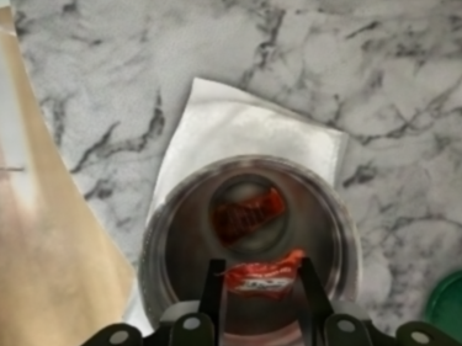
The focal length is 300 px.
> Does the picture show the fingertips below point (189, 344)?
no
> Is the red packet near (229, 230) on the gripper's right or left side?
left
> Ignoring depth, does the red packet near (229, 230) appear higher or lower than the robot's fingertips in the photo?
higher
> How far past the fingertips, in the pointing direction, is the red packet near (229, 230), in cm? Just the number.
10.6
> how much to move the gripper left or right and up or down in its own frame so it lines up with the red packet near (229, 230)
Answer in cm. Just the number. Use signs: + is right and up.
[-1.9, -2.3]
